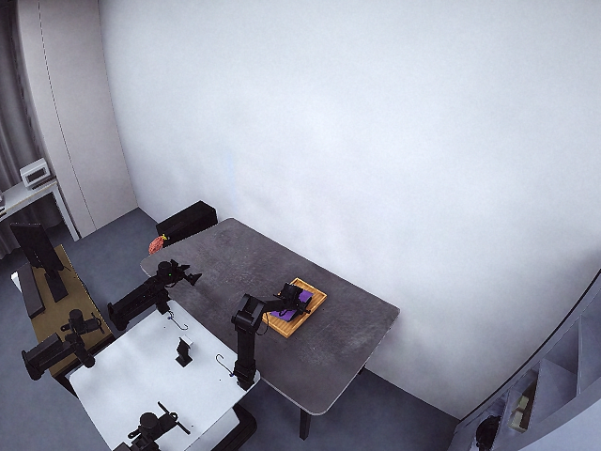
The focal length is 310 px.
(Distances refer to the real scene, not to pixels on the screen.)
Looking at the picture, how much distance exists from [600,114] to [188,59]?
204.7 centimetres

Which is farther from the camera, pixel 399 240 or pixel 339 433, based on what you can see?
pixel 339 433

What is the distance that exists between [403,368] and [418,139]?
141.6 cm

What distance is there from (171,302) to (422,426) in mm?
1735

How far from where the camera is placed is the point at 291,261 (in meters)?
1.809

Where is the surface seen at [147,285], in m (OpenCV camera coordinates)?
(-0.716, 0.280, 1.320)

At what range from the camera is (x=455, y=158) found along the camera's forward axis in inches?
39.11

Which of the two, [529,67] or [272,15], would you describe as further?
[272,15]

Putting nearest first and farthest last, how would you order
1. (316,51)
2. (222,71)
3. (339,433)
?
(316,51), (222,71), (339,433)

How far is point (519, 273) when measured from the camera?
1002 mm

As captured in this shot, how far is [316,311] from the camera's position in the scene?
4.986ft

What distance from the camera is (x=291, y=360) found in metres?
1.294

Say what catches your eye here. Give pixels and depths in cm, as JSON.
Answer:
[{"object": "screen", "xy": [36, 253], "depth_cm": 140.4}, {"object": "wooden tray", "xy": [281, 323], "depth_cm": 144.7}]

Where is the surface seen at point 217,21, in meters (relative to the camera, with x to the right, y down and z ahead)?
(-0.440, -1.081, 1.358)

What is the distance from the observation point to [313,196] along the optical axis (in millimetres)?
1550

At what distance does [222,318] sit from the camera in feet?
4.808

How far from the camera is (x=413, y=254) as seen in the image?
4.311 feet

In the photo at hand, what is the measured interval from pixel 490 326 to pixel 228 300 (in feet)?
4.291
